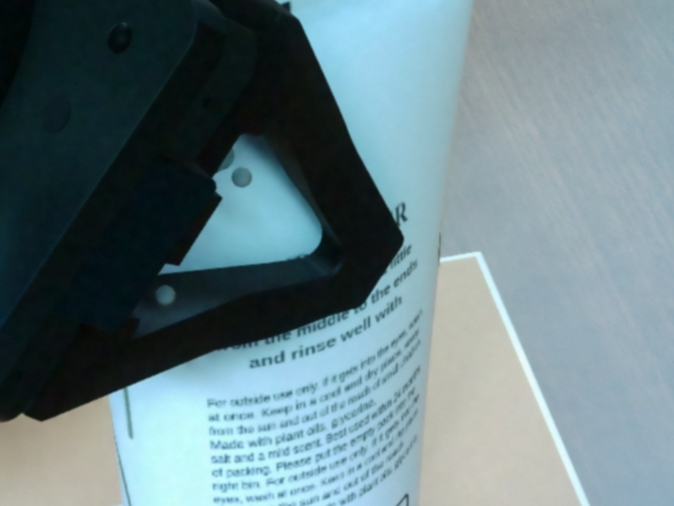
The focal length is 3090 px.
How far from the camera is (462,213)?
0.978 meters

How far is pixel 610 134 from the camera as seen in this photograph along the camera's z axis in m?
1.008

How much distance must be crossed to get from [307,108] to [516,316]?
1.621ft

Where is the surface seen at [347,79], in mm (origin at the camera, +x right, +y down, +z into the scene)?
(2, -27, 485)

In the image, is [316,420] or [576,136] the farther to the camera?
[576,136]

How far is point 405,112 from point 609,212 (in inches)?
19.18

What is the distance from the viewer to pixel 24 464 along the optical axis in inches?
29.24

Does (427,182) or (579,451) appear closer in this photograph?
(427,182)

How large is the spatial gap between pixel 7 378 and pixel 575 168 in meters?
0.597

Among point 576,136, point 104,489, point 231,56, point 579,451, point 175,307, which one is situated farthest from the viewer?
point 576,136

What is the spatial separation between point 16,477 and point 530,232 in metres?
0.275

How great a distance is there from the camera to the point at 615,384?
0.914m

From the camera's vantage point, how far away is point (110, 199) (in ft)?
1.323

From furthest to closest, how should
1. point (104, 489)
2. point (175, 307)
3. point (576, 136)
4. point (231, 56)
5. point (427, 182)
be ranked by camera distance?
point (576, 136) → point (104, 489) → point (427, 182) → point (175, 307) → point (231, 56)

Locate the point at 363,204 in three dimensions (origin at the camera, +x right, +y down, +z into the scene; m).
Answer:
(0.004, -0.008, 0.483)

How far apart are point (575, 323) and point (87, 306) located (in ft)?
1.750

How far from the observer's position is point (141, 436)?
0.509 metres

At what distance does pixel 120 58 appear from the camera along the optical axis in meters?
0.404

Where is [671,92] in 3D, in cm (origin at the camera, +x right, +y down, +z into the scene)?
(11.1, -5.3, 102.5)

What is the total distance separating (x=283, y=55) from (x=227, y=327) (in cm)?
5.7

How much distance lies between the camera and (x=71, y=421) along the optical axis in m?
0.754

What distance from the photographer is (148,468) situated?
514 mm
